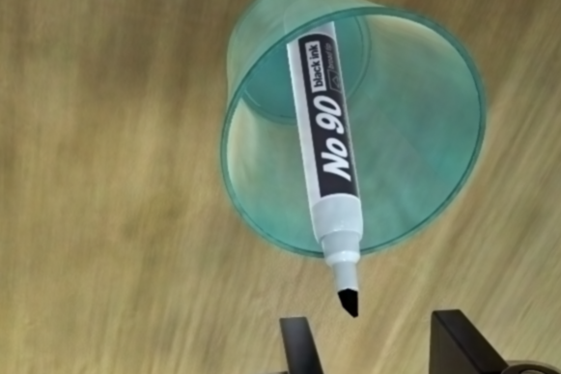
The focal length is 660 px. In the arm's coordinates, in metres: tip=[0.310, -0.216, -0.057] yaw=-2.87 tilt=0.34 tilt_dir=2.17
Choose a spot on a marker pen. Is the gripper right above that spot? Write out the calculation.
Marker pen: at (317, 129)
Spot straight below the gripper: (336, 270)
Gap right in the image ≈ 0.001 m
Gap up in the image ≈ 0.028 m
Image right, in the arm's axes = (cos(yaw), sin(yaw)) = (cos(-2.87), sin(-2.87)) = (-0.963, -0.268)
Image up, in the arm's axes = (-sin(yaw), cos(yaw)) = (0.268, -0.963)
Move = gap right × image right + gap up × image up = 0.001 × (-0.963, -0.268) + 0.028 × (0.268, -0.963) = (0.007, -0.027) m
Target = tip + move = (0.310, -0.216) + (0.007, -0.027) = (0.317, -0.243) m
Length of the move = √(0.007² + (-0.027)²) = 0.028 m
Lined up (within 0.02 m)? 0.028 ≥ 0.02, so no
